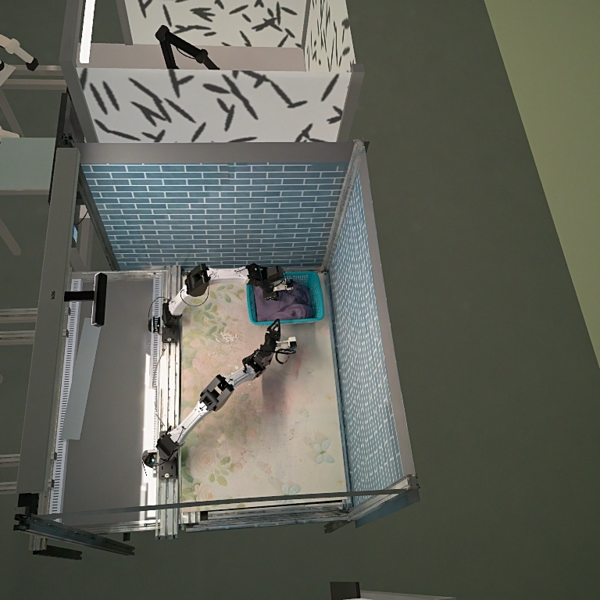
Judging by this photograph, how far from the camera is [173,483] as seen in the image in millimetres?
2430

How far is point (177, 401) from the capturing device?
258.2 centimetres

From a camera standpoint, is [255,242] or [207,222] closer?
[207,222]

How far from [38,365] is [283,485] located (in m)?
1.224

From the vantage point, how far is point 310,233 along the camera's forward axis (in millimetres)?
2695

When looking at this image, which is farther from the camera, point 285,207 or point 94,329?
point 94,329

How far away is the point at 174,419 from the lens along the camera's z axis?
2.553m

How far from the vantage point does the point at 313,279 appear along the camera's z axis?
2830 millimetres

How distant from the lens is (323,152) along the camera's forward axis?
217.8cm

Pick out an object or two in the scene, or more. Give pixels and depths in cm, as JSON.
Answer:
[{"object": "turquoise plastic basket", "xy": [312, 276], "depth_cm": 282.2}]

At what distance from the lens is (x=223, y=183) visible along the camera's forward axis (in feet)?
7.551

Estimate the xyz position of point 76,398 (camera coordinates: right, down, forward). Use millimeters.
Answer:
(-971, 430, 2536)

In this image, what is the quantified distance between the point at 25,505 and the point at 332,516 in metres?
1.351

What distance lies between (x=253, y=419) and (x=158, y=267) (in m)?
0.897

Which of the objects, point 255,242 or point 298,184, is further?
point 255,242

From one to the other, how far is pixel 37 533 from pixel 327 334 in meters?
1.535

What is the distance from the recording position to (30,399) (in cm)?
159.7

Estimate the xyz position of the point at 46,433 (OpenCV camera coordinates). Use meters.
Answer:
(-0.680, 0.357, 1.563)
